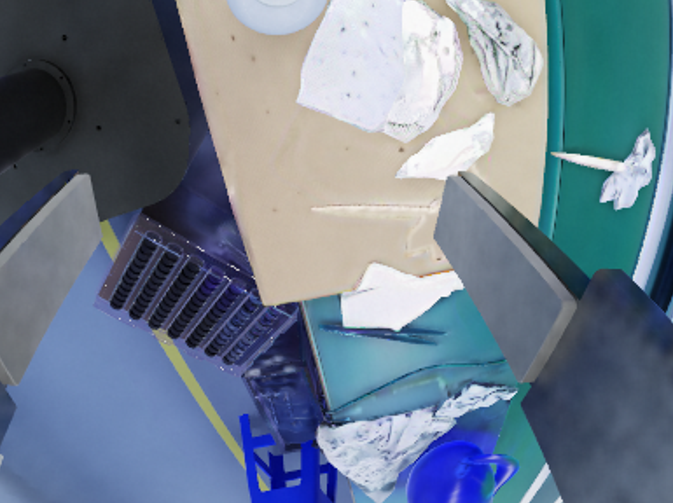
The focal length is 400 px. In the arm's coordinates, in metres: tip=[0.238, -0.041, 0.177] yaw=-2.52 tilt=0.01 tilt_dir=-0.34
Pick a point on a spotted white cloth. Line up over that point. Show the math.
Spotted white cloth: pixel (362, 28)
Spot straight below the gripper: (270, 84)
Error right in the image ≈ 0.060 m
Error up in the image ≈ 0.043 m
Image right, in the arm's axes = (cos(yaw), sin(yaw)) = (cos(-2.52), sin(-2.52)) = (-0.813, -0.582)
Image up, in the arm's axes = (-sin(yaw), cos(yaw)) = (0.582, -0.813)
Move = error right × image right + error up × image up = 0.060 × (-0.813, -0.582) + 0.043 × (0.582, -0.813) = (-0.024, -0.070) m
Target = tip + move = (0.238, -0.041) + (-0.024, -0.070) = (0.214, -0.111) m
Distance to move = √((-0.024)² + (-0.070)²) = 0.074 m
Lined up before moving (within 0.02 m)? 0.074 ≥ 0.02, so no
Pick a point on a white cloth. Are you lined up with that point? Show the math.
White cloth: pixel (429, 161)
Spot straight below the gripper: (270, 84)
Error right in the image ≈ 0.119 m
Error up in the image ≈ -0.049 m
Image right, in the arm's axes = (cos(yaw), sin(yaw)) = (cos(-2.52), sin(-2.52)) = (-0.813, -0.582)
Image up, in the arm's axes = (-sin(yaw), cos(yaw)) = (0.582, -0.813)
Move = error right × image right + error up × image up = 0.119 × (-0.813, -0.582) + (-0.049) × (0.582, -0.813) = (-0.125, -0.029) m
Target = tip + move = (0.238, -0.041) + (-0.125, -0.029) = (0.113, -0.070) m
Distance to move = √((-0.125)² + (-0.029)²) = 0.128 m
Lined up (within 0.02 m)? 0.128 ≥ 0.02, so no
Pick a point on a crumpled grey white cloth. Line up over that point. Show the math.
Crumpled grey white cloth: pixel (504, 75)
Spot straight below the gripper: (270, 84)
Error right in the image ≈ 0.168 m
Error up in the image ≈ 0.026 m
Image right, in the arm's axes = (cos(yaw), sin(yaw)) = (cos(-2.52), sin(-2.52)) = (-0.813, -0.582)
Image up, in the arm's axes = (-sin(yaw), cos(yaw)) = (0.582, -0.813)
Move = error right × image right + error up × image up = 0.168 × (-0.813, -0.582) + 0.026 × (0.582, -0.813) = (-0.121, -0.119) m
Target = tip + move = (0.238, -0.041) + (-0.121, -0.119) = (0.117, -0.160) m
Distance to move = √((-0.121)² + (-0.119)²) = 0.170 m
Lined up before moving (within 0.02 m)? 0.170 ≥ 0.02, so no
